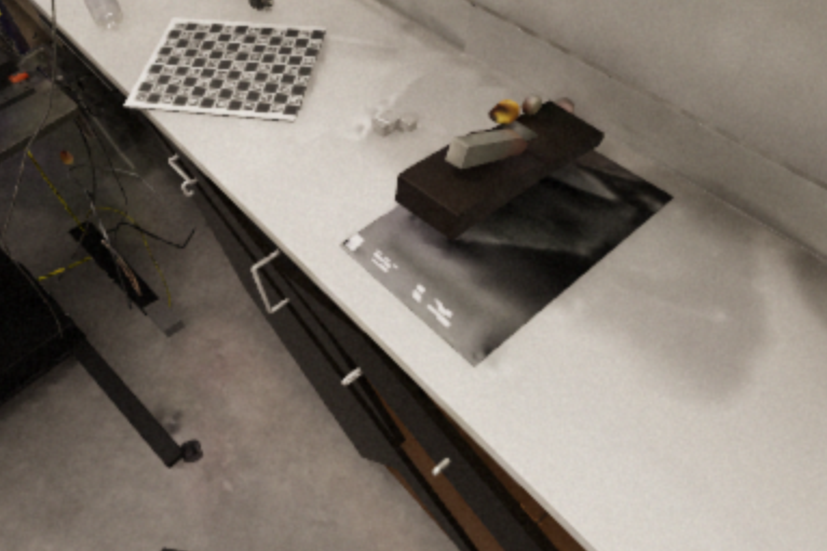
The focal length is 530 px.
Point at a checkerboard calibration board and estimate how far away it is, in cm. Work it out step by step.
Pixel: (210, 57)
Endpoints: (149, 61), (310, 75)
Apparent span = sqrt((310 - 149)^2 + (75 - 61)^2) = 162 px
Real span: about 36.9 cm
Depth = focal length * real span / apparent span = 530 * 36.9 / 162 = 120.7 cm
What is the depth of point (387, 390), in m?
0.941
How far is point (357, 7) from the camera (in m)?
1.282
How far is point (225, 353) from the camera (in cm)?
180.7
